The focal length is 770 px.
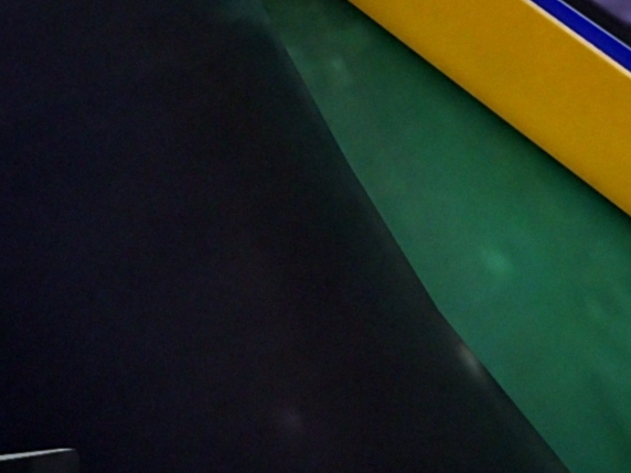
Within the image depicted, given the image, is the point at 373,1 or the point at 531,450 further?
the point at 373,1

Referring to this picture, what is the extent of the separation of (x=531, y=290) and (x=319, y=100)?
0.081 m

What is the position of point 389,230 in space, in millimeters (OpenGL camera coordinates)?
(20, 2, -211)

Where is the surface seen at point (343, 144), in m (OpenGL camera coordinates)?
(0.008, 0.026, -0.221)

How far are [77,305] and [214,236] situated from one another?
3.9 cm

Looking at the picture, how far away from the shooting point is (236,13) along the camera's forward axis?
0.769 ft

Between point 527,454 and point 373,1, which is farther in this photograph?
point 373,1

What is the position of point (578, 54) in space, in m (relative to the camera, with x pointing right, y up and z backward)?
(0.062, 0.043, -0.179)

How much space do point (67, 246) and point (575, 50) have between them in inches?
5.46

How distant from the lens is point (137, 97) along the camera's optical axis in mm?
224

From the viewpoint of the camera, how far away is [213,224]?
0.211 m

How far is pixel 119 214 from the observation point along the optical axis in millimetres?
212

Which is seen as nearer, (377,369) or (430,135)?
(377,369)

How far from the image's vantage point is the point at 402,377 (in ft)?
0.646

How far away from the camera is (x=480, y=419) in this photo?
0.193m

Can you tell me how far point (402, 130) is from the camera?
222mm

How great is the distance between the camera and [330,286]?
0.673ft

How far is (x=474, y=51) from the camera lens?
208mm

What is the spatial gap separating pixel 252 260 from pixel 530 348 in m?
0.077

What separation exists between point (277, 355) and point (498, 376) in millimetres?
57

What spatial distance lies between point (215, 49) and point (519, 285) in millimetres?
112
